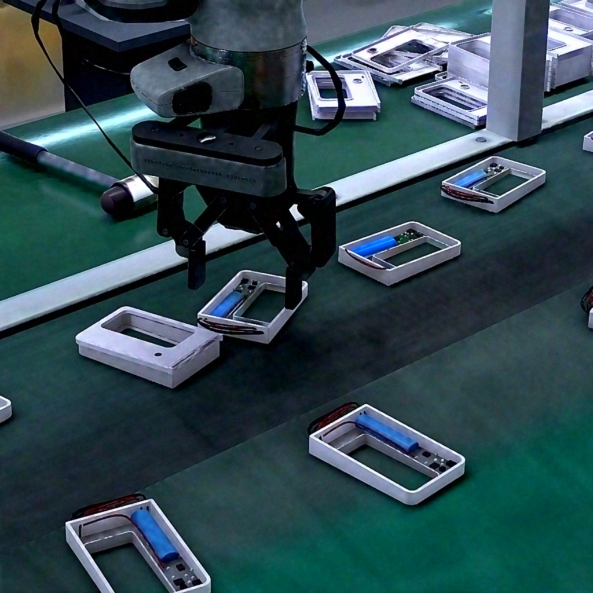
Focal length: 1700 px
How do the white housing @ (102,526) and the mallet @ (134,196) compare, which is closer to the camera?
=> The white housing.
So which is further, pixel (425,577) or pixel (17,260)?
=> Pixel (17,260).
If I'm looking through this camera, how far away is pixel (568,478)?
=> 1.20 metres.
Would you say pixel (299,549) lies more than 2 metres from where the camera is?
=> No.
Which one is closer up, pixel (407,349) or pixel (371,521)?
=> Pixel (371,521).
Estimate depth: pixel (208,435).
=> 1.25 metres.
The mallet @ (134,196) and the white housing @ (102,526): distance?
=> 0.49 metres.
How far apart are pixel (407,349) and pixel (299,549) in real space, point to point?
=> 0.29 metres.
